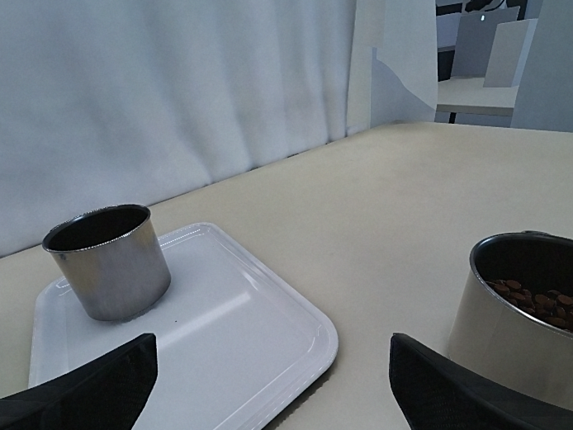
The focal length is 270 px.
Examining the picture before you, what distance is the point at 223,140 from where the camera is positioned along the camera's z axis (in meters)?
0.522

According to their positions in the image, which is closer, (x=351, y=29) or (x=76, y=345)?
(x=76, y=345)

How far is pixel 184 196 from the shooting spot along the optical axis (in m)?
0.489

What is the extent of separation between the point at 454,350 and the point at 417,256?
118mm

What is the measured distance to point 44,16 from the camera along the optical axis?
12.88 inches

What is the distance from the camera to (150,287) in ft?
0.798

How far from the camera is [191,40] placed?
17.17 inches

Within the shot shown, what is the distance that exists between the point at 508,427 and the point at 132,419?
0.113 metres

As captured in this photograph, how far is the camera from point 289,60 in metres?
0.569

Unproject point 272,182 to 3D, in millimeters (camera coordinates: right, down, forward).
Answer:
(-27, -59, 502)

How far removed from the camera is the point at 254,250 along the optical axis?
321 mm

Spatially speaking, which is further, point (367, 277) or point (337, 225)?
point (337, 225)

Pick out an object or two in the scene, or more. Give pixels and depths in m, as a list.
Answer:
- steel mug (123, 246): 0.215 m

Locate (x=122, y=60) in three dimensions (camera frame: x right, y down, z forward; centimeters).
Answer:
(-23.5, -22.1, 38.8)

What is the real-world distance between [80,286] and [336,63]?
2.166 feet

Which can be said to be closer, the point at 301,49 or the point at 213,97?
the point at 213,97

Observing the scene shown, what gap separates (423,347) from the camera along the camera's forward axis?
0.099 metres

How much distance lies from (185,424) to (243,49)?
1.780 feet
